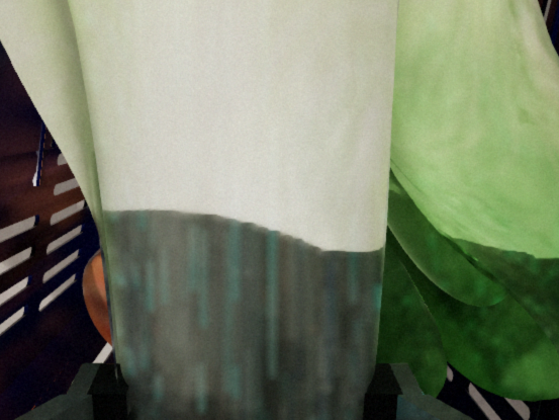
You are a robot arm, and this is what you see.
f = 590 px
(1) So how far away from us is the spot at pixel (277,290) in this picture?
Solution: 12.3 cm
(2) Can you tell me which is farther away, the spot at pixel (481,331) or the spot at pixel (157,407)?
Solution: the spot at pixel (481,331)
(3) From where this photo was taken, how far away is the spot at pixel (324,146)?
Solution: 12.1 cm
